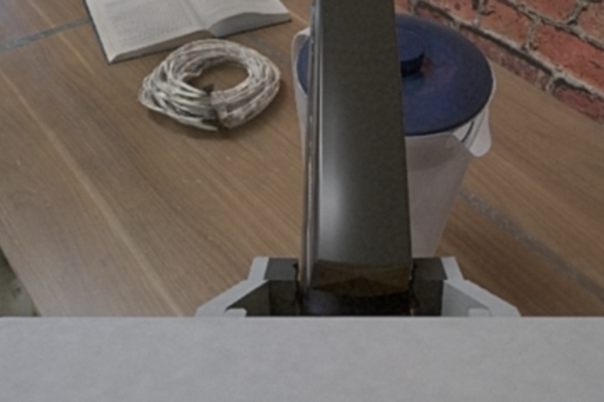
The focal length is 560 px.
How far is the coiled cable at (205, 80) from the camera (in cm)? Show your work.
Real size ≈ 15.9 cm
Opposite edges: (162, 63), (267, 105)
Size in pixels = √((267 - 162)² + (105 - 63)²) = 113 px
Depth = focal length · real size / size in pixels = 560 · 15.9 / 113 = 78.8 cm
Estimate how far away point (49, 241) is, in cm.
64.1
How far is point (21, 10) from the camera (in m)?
0.972
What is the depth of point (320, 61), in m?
0.196
